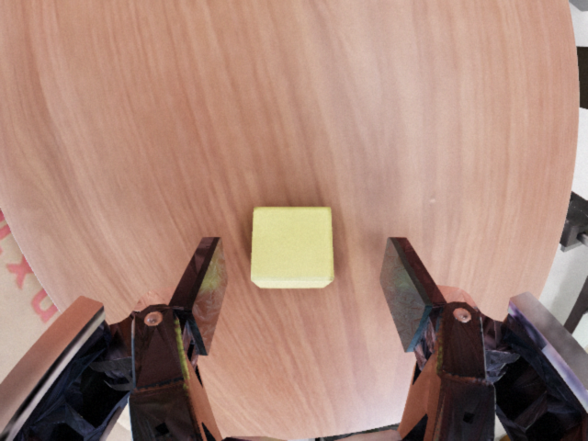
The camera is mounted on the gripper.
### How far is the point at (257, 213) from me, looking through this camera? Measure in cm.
10.3 centimetres.

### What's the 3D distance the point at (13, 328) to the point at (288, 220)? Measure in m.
0.205 metres.

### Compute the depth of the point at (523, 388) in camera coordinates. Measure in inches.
1.9 inches.

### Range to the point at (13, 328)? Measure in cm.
10.9 centimetres.

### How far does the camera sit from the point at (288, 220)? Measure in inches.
4.0 inches.

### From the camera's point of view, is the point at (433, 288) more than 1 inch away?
Yes.

